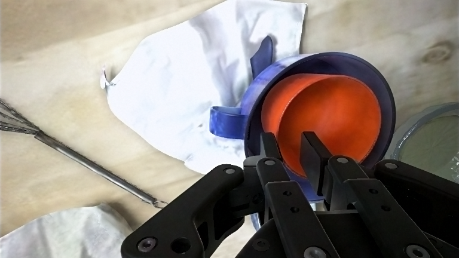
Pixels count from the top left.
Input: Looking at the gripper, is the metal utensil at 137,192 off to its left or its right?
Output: Left.
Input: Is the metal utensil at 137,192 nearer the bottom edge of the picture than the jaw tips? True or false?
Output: True.
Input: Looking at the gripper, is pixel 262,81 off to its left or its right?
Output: Left.
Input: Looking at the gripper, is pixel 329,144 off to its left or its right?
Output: Right.
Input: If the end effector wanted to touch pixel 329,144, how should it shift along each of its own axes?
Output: 5 cm right, 2 cm down, 5 cm forward.
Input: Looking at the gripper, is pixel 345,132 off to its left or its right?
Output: Right.
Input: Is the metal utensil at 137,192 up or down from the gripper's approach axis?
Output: Down.
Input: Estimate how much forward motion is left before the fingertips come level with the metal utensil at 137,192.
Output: 5 cm forward.
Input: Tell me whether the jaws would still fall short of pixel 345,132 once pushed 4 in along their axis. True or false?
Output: False
